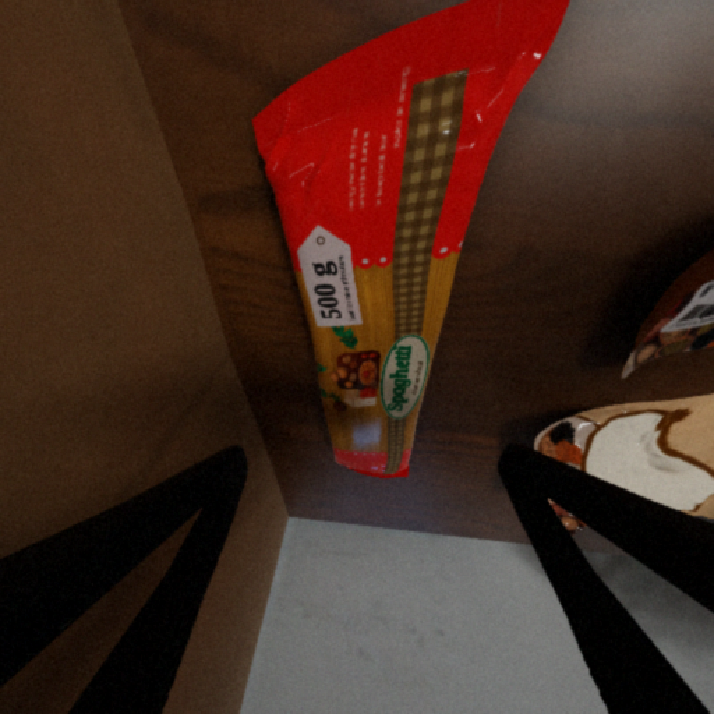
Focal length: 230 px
Give the depth of point <692, 251> relative to the camera. No need to be exact.
approx. 12 centimeters
How far away does point <243, 589> sit from the point where this was shot? No need to be exact.
approx. 27 centimeters
Guess how far point <29, 587> is from the lens. No need to be exact.
approx. 3 centimeters
depth from camera for point <311, 41>
No need to be exact.
approx. 9 centimeters
What depth does the camera see point <642, 247> at? No need to be exact.
approx. 12 centimeters
Could you estimate how far point <29, 274> is from the camera? No need to be exact.
approx. 7 centimeters
Estimate the distance between the camera and point <336, 173>. No need to be exact.
approx. 9 centimeters
Estimate how far point <243, 589> lies from point <692, 251> in the physical scene. No need to be exact.
approx. 47 centimeters
